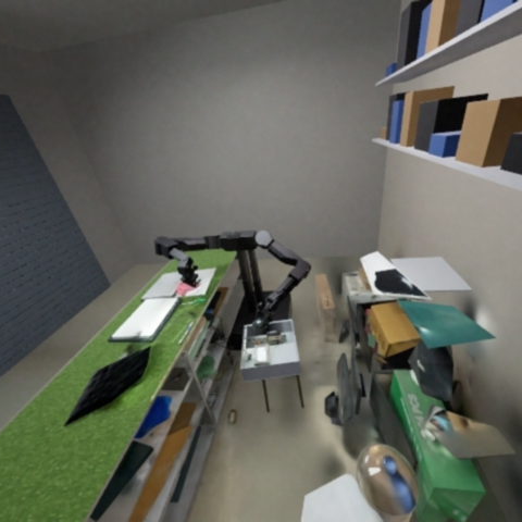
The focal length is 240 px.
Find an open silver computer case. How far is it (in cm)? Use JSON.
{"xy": [289, 362], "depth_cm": 142.1}
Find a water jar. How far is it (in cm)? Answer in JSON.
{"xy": [395, 484], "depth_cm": 101.2}
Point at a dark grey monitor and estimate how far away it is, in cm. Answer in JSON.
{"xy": [344, 417], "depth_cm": 140.6}
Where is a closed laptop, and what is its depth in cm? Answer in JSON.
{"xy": [159, 309], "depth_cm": 158.4}
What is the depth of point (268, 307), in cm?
152.4
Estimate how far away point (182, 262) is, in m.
1.562
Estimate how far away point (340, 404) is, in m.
1.514
